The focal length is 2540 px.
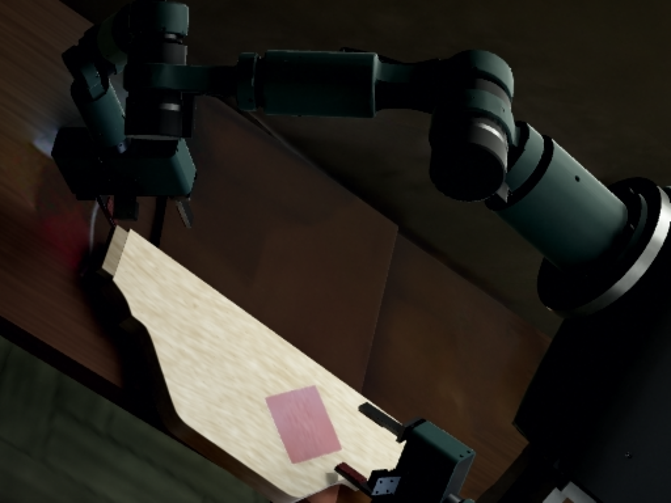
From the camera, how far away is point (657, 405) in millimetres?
2560

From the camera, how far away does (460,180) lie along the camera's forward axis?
2.457 m

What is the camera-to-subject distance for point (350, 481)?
3.183m

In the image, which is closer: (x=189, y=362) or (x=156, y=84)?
(x=156, y=84)

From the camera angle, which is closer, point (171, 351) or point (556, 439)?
point (556, 439)

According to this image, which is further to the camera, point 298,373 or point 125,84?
point 298,373

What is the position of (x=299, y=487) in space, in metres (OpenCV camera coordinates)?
(-0.045, 0.294, 3.156)

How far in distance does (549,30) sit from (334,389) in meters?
0.536

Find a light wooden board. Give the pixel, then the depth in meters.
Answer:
(205,398), 3.112 meters

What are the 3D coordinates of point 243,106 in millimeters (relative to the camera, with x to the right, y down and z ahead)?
(-93, -146, 2562)

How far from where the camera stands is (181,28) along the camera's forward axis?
2570 mm

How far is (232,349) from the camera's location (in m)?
3.180

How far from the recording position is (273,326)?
329.2 cm

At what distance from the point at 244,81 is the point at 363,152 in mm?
934

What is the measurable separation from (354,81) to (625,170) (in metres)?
0.983

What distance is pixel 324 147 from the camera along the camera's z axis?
347.0cm

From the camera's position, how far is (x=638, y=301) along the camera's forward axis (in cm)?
254.8

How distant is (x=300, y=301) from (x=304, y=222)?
128 millimetres

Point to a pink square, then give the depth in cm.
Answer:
[309,439], 320.1 cm
